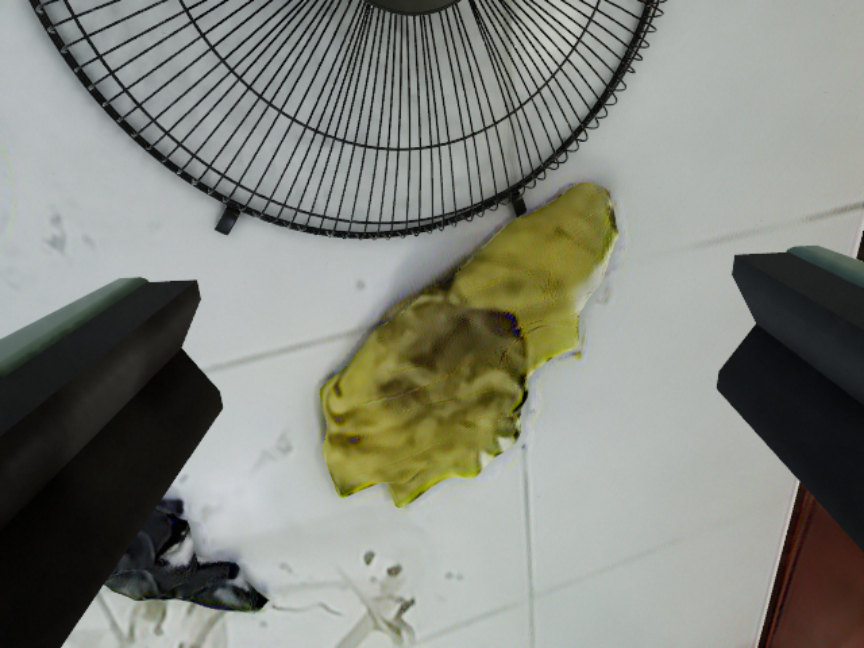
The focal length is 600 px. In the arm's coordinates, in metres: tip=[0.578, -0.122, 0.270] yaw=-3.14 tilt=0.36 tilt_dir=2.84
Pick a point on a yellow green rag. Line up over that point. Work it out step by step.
Yellow green rag: at (429, 404)
Going straight down, the gripper lands at: (268, 97)
Gap right in the picture: about 0.090 m
Gap up in the picture: about -0.253 m
Picture right, in the arm's axes = (cos(yaw), sin(yaw)) = (cos(-3.14), sin(-3.14)) = (-1.000, -0.002)
Picture up, in the arm's axes = (-sin(yaw), cos(yaw)) = (0.002, -1.000)
Move = gap right * picture right + gap up * picture up = 0.090 * (-1.000, -0.002) + (-0.253) * (0.002, -1.000) = (-0.091, 0.253) m
Goal = tip + move = (0.578, -0.122) + (-0.091, 0.253) = (0.487, 0.131) m
Length of the move = sqrt((-0.091)^2 + 0.253^2) = 0.269 m
Lined up before the move (within 0.02 m)? 0.269 >= 0.02, so no
